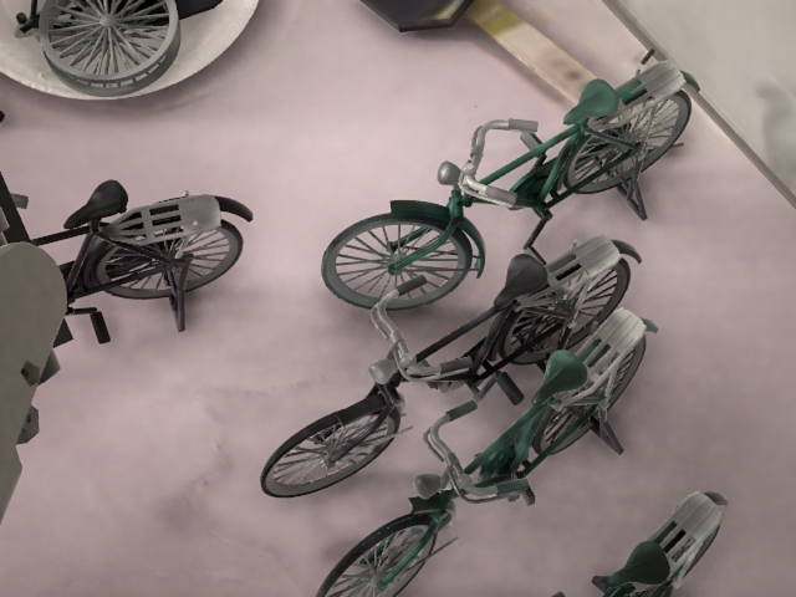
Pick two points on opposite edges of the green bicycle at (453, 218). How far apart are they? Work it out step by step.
Real size ~ 17.7 cm
Edges: (321, 272), (686, 125)
Size in the image = sqrt((686 - 321)**2 + (272 - 125)**2) = 393 px
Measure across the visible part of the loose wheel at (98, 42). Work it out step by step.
Real size ~ 6.0 cm
Edges: (41, 42), (172, 42)
Size in the image = 172 - 41 = 131 px
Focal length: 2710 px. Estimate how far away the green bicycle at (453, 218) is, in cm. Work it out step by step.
Distance = focal length * real size / size in the image = 2710 * 17.7 / 393 = 122.1 cm
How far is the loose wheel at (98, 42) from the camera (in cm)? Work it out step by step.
Distance = focal length * real size / size in the image = 2710 * 6.0 / 131 = 124.1 cm
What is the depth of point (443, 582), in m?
1.128
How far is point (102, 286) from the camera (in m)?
1.157
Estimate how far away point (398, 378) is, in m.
1.088
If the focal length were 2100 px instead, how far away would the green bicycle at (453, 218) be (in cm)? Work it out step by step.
Distance = focal length * real size / size in the image = 2100 * 17.7 / 393 = 94.6 cm
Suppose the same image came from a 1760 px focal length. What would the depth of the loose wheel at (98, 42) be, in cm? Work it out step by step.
Distance = focal length * real size / size in the image = 1760 * 6.0 / 131 = 80.6 cm
